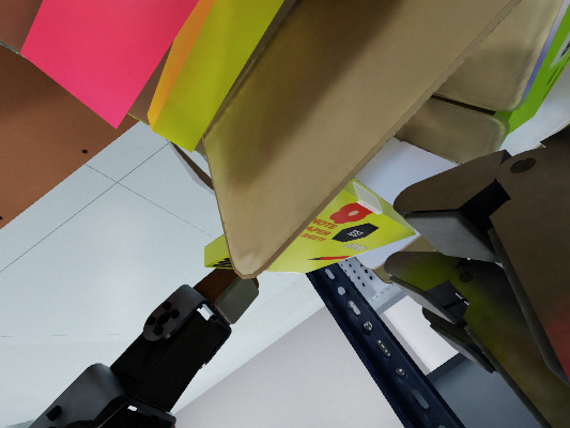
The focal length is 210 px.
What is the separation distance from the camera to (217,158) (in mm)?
81

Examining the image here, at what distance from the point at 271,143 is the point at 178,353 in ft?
0.331

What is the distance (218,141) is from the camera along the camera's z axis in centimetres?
8.5

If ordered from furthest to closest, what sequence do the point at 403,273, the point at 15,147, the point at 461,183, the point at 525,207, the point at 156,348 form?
the point at 15,147 → the point at 403,273 → the point at 156,348 → the point at 461,183 → the point at 525,207

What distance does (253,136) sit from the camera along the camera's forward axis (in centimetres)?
7.1

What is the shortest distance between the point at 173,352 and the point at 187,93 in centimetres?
10.6

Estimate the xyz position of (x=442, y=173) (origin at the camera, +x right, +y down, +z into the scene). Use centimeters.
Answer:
(5.9, -1.5, 8.2)

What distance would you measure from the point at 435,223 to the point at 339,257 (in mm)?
63

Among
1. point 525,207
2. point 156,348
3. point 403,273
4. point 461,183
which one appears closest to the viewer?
point 525,207

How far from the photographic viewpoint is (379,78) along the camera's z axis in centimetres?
4.7

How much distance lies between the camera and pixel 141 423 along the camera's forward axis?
89mm

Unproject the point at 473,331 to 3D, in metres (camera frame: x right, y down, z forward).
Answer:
(0.066, 0.041, 0.077)

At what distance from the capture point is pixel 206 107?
74mm

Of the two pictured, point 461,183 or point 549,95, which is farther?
point 549,95

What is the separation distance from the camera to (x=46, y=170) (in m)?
0.530

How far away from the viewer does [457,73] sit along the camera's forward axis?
0.078 metres

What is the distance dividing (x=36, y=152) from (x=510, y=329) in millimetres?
809

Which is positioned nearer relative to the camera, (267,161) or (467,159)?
(267,161)

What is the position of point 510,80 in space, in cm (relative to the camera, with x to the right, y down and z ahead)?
(6.9, -4.1, 6.7)

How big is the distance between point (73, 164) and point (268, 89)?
73.1 cm

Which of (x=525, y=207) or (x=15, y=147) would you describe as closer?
(x=525, y=207)

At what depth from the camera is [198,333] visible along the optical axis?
10.5cm
